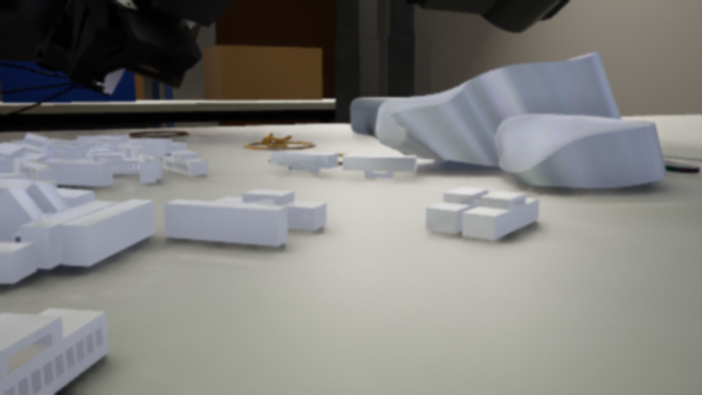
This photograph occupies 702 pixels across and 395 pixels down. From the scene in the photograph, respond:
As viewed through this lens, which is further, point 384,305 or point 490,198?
point 490,198

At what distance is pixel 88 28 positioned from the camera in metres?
0.460

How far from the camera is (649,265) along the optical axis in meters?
0.121

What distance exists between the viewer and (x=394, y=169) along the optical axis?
0.239m

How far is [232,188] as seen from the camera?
0.219 meters

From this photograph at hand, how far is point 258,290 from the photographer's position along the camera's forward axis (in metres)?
0.106

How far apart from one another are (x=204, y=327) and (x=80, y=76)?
0.477 meters

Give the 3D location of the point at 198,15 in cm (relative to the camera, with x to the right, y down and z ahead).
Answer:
(-11.2, -13.3, 45.9)

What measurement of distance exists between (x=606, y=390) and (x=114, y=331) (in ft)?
0.212

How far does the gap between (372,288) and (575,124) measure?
0.142m

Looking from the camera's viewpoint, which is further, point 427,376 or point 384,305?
point 384,305

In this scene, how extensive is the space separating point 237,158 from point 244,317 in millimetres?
231

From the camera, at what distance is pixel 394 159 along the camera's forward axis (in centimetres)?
23.8

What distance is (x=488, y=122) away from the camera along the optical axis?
0.846 ft

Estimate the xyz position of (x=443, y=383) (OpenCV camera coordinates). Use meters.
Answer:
(0.011, 0.021, 0.072)

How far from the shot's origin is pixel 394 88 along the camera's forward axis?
0.992 meters

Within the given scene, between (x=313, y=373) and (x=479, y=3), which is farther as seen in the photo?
(x=479, y=3)
